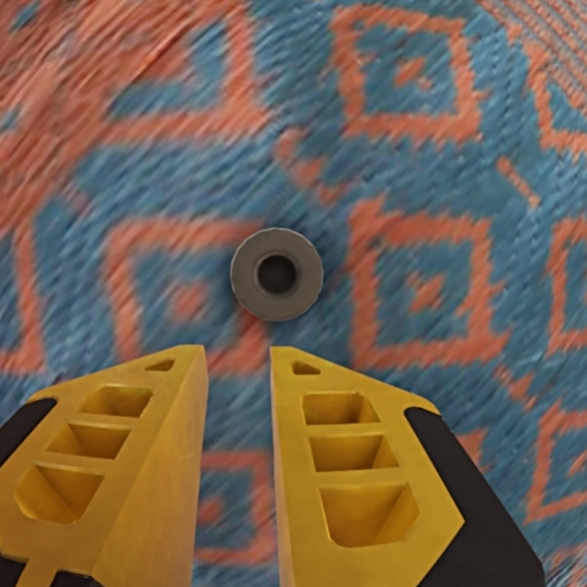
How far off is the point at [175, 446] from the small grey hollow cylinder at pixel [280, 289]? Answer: roughly 5.9 centimeters
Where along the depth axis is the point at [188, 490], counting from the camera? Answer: roughly 7.6 centimeters
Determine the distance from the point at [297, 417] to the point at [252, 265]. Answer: roughly 5.2 centimeters
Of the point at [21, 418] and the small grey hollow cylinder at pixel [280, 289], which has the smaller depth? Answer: the point at [21, 418]
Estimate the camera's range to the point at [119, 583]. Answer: roughly 3.9 centimeters
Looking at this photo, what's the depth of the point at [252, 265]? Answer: roughly 10.7 centimeters
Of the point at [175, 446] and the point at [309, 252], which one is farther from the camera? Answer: the point at [309, 252]
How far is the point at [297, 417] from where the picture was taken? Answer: roughly 6.3 centimeters
